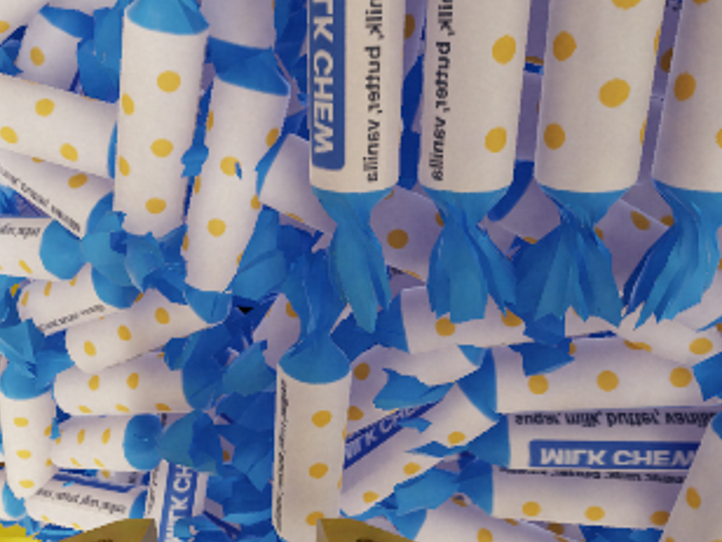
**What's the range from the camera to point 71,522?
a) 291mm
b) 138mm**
b

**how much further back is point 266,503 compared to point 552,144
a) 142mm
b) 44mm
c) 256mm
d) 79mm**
b

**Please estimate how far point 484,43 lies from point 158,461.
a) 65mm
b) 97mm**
b

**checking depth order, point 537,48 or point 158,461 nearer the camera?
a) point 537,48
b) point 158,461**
a

